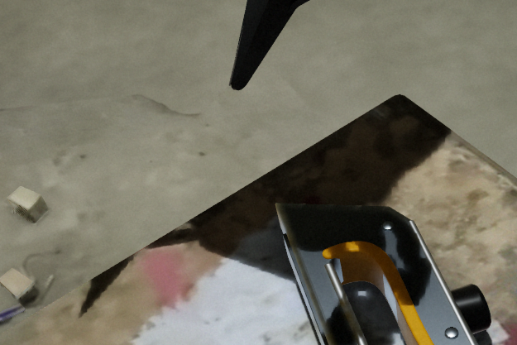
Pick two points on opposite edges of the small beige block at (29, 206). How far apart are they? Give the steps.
Real size ≈ 4.4 cm
Endpoints: (14, 191), (41, 217)
Apparent size = √((41 - 14)² + (217 - 191)²) = 37 px
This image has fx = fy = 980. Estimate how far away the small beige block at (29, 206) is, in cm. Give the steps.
Distance from the camera = focal length · real size / apparent size = 980 · 4.4 / 37 = 116.5 cm
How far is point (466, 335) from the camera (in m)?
0.368
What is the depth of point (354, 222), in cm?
41.0
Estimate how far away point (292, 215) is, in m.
0.417
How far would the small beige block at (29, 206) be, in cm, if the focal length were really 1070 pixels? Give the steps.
Distance from the camera = focal length · real size / apparent size = 1070 · 4.4 / 37 = 127.2 cm
